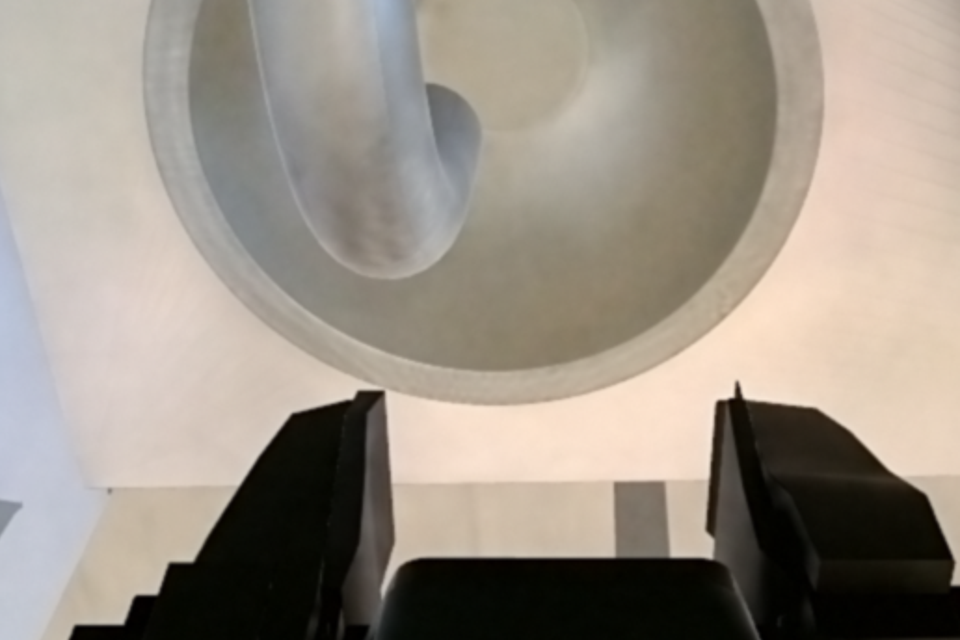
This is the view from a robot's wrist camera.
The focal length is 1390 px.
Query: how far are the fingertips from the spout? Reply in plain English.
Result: The fingertips are 5.1 centimeters from the spout.
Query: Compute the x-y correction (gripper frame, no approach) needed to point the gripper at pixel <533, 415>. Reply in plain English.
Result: Go 0.2 centimeters to the left and 11.1 centimeters down.
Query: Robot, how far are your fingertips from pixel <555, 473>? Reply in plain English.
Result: It's 21.4 centimeters.
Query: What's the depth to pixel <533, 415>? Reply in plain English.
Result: 38.0 centimeters or so.
